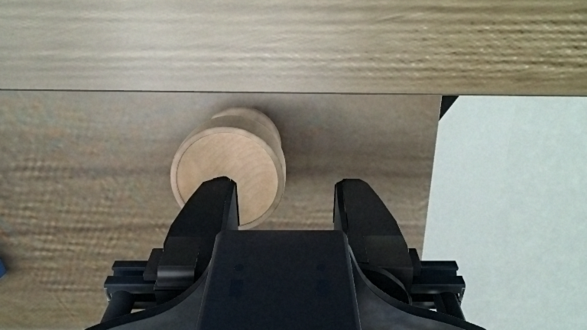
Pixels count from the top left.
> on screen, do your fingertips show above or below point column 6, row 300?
above
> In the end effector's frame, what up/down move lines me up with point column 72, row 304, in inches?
down: 4.5 in
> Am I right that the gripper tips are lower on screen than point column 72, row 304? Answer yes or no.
no
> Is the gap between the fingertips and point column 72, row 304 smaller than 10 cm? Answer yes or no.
no
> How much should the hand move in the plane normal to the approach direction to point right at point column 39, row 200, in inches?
left: 5.4 in and down: 1.9 in
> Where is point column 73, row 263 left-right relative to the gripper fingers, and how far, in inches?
left: 4.9 in
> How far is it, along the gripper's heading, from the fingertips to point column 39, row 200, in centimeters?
about 7.1 cm
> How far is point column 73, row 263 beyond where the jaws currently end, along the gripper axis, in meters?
about 0.062 m
